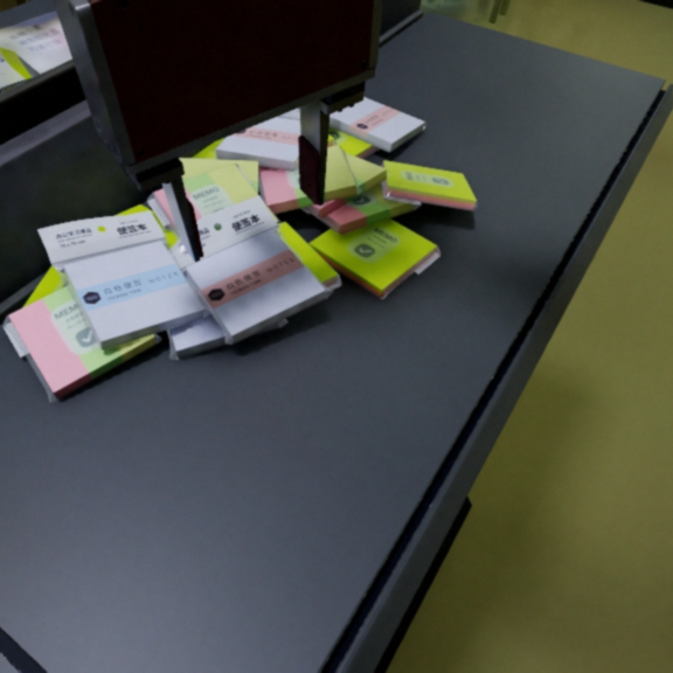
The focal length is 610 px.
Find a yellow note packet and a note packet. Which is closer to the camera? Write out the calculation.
Yellow note packet: pixel (449, 186), depth ≈ 54.5 cm
Note packet: pixel (252, 256), depth ≈ 46.5 cm
Depths: 46.5 < 54.5
Closer: note packet
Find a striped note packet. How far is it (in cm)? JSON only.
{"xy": [62, 358], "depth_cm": 41.8}
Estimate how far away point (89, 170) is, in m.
0.48
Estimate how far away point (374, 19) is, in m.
0.31
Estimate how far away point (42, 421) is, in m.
0.40
